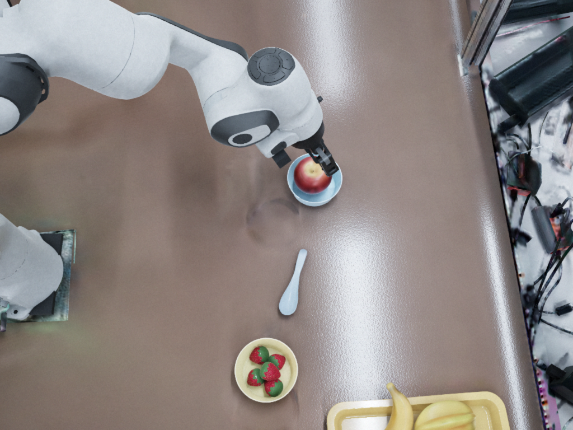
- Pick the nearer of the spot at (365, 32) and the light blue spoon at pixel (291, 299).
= light blue spoon at pixel (291, 299)
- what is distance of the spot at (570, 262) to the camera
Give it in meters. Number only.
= 1.24
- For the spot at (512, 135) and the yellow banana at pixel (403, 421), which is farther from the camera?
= spot at (512, 135)
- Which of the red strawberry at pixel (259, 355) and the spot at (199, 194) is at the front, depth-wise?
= red strawberry at pixel (259, 355)
